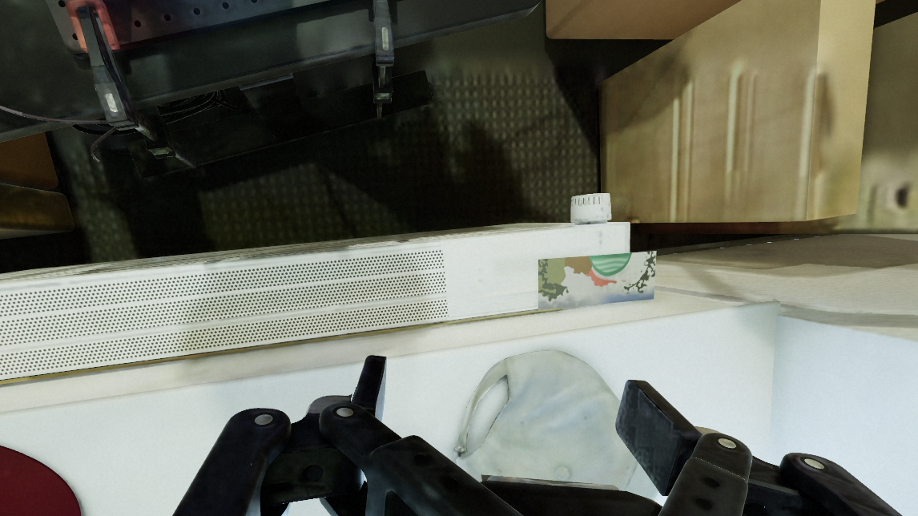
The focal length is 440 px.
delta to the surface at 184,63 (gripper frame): left 10 in, up 7 in, forward 12 in
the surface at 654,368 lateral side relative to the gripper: right
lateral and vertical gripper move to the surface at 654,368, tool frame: right 10 in, down 6 in
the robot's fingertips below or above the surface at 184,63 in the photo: below
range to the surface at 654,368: 21 in
